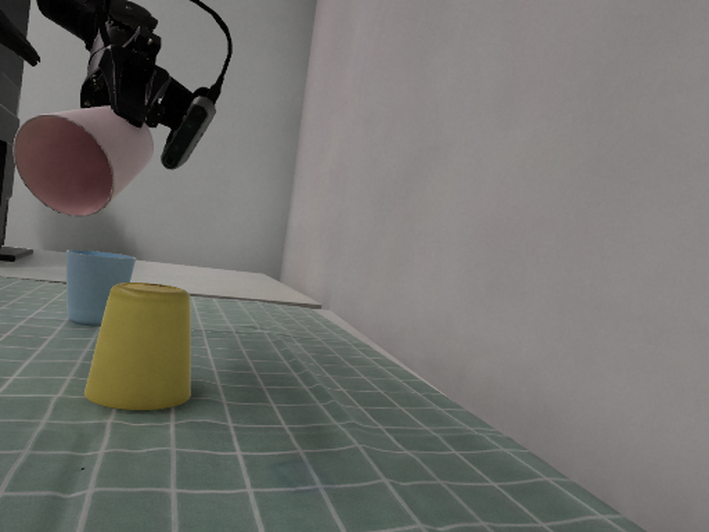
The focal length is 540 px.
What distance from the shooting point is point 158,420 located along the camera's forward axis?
0.367 metres

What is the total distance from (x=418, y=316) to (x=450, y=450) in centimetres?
26.1

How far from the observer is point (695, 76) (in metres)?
0.307

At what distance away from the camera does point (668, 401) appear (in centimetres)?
29.8

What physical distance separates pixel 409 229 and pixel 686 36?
412mm

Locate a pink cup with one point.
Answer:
(83, 151)

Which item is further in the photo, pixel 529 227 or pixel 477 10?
pixel 477 10

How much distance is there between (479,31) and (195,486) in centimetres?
51.8

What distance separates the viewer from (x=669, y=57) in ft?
1.070

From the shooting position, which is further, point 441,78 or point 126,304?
point 441,78

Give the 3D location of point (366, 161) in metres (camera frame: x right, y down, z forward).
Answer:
(0.020, -0.181, 0.929)

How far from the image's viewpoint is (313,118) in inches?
57.98

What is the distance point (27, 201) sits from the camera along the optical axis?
150.9 centimetres

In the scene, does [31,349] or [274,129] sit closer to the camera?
[31,349]

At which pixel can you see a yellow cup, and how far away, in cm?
(135, 320), 37.7 cm

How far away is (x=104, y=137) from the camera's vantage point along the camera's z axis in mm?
376

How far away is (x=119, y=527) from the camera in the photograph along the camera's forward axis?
0.236 metres

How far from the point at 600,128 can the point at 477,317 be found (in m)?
0.204

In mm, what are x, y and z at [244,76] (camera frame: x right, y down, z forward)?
(-335, -576, 1630)
